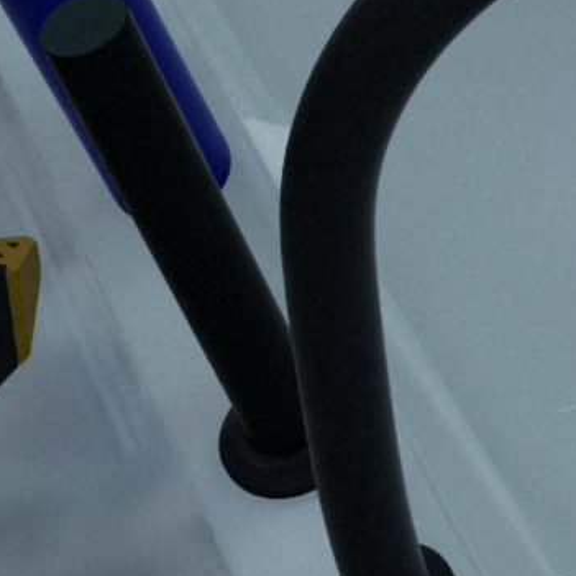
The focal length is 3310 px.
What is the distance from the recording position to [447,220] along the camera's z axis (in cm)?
156.9

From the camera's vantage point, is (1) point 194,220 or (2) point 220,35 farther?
(2) point 220,35

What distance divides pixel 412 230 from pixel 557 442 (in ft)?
0.42

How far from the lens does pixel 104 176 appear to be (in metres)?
1.13

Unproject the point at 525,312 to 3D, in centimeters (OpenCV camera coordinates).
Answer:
(11.5, 1.2, 159.0)

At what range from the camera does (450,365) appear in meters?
1.57

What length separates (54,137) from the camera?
118.1cm

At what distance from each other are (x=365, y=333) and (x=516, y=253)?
0.73 m

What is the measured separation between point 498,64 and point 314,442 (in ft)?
2.24

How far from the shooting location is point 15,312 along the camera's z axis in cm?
103.4

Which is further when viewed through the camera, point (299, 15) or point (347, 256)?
point (299, 15)

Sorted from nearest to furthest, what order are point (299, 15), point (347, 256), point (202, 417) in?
point (347, 256), point (202, 417), point (299, 15)

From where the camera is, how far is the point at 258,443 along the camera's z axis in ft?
3.45

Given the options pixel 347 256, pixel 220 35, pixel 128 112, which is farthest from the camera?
pixel 220 35

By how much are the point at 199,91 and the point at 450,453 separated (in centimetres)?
19.0

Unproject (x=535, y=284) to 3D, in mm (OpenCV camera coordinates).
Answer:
(119, -2, 1587)

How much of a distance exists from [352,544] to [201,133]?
0.24 m

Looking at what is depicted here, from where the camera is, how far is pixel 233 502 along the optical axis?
41.60 inches

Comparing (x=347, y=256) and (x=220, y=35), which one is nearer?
(x=347, y=256)

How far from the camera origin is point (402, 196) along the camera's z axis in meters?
1.56

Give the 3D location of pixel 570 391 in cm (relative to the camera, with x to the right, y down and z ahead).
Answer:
(13.7, 5.0, 160.4)

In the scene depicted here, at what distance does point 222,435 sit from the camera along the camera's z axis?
3.497 feet

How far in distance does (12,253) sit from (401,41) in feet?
0.93
